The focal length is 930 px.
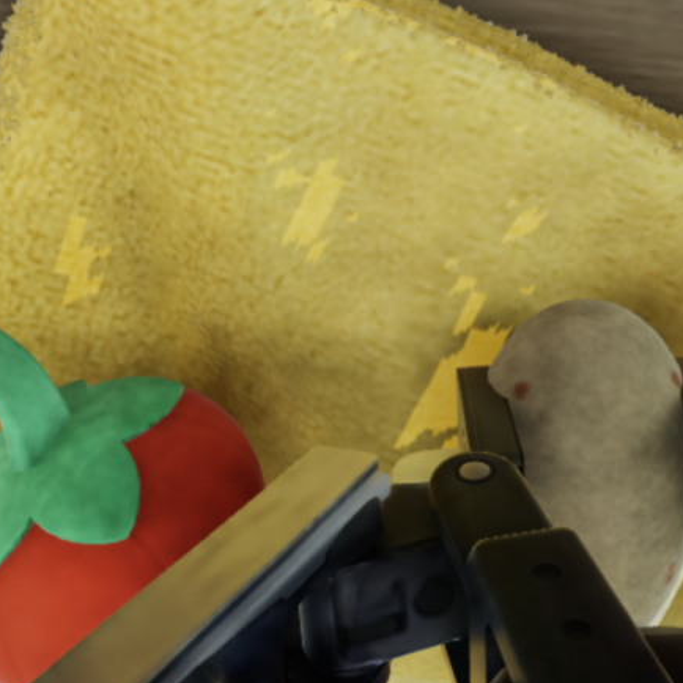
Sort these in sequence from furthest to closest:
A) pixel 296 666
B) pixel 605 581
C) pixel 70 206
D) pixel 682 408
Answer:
pixel 70 206, pixel 682 408, pixel 296 666, pixel 605 581

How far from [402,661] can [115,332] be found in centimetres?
9.2

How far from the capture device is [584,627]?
8.5 cm

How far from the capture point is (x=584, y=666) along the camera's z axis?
0.080m

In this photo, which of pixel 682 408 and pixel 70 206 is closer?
pixel 682 408

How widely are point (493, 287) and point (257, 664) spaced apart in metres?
0.093

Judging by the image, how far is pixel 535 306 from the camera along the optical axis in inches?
7.01

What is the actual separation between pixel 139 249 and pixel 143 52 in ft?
0.145

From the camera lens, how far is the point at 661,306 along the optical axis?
17.6cm

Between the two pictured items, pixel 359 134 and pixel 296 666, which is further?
pixel 359 134

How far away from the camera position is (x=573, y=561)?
0.311 feet

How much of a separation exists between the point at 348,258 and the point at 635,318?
0.174ft

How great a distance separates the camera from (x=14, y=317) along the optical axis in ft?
0.611

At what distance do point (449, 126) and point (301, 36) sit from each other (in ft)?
0.097

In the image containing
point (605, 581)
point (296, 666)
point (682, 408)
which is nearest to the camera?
point (605, 581)

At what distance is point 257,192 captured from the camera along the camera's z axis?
0.538 feet

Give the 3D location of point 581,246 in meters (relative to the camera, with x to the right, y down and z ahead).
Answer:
(0.047, -0.018, 0.177)

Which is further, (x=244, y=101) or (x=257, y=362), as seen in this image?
(x=257, y=362)

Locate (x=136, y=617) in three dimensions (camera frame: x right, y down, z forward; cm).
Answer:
(-1.9, 2.6, 9.3)

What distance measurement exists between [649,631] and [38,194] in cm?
13.2

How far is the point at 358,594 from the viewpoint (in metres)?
0.116

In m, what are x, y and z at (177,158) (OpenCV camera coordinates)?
(-0.029, -0.032, 0.164)

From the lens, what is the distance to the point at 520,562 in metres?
0.095
